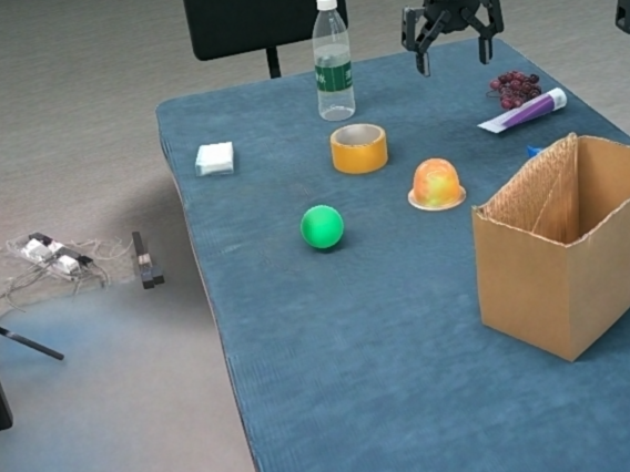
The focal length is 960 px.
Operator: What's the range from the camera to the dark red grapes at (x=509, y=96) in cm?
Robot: About 161 centimetres
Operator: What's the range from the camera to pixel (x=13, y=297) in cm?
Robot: About 276 centimetres
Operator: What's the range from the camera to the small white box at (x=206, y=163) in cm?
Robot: About 158 centimetres
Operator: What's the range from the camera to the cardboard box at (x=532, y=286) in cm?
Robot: About 105 centimetres
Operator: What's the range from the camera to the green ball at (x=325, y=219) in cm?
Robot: About 131 centimetres
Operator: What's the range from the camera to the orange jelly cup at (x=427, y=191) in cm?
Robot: About 139 centimetres
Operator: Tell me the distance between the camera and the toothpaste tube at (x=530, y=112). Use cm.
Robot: About 159 centimetres
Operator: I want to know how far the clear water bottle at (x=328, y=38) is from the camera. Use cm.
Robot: About 162 centimetres
